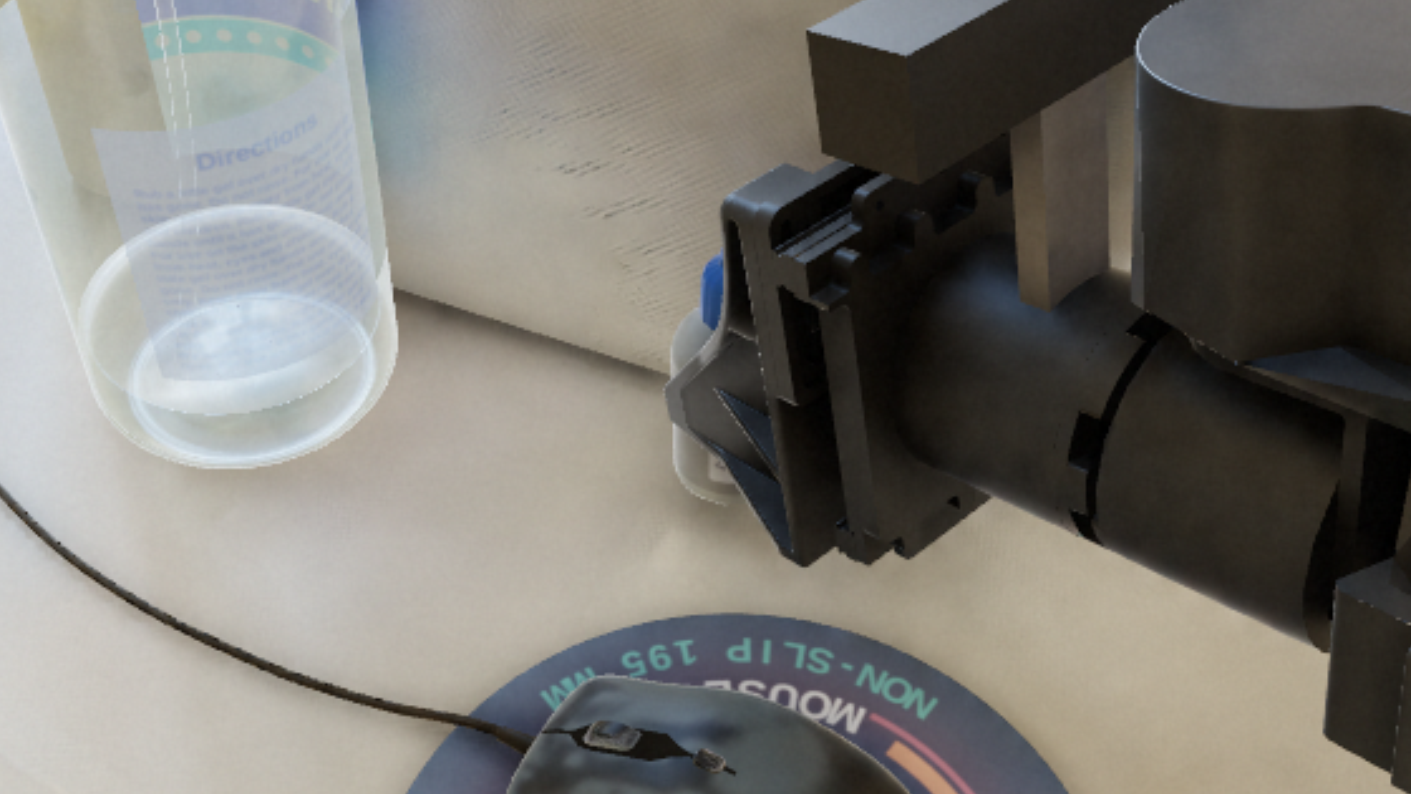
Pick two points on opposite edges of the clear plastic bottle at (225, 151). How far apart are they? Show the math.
Real size ~ 9.3 cm
Edge pixels: (20, 178), (372, 133)
Size in pixels = sqrt((372 - 20)**2 + (178 - 133)**2) = 355 px
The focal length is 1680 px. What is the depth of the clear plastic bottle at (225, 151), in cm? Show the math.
Distance from the camera = focal length * real size / size in pixels = 1680 * 9.3 / 355 = 44.0 cm
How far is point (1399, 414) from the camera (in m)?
0.276
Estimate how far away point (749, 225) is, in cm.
35.8
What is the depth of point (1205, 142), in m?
0.273
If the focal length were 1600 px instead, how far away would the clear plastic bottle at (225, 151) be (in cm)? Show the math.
Distance from the camera = focal length * real size / size in pixels = 1600 * 9.3 / 355 = 41.9 cm
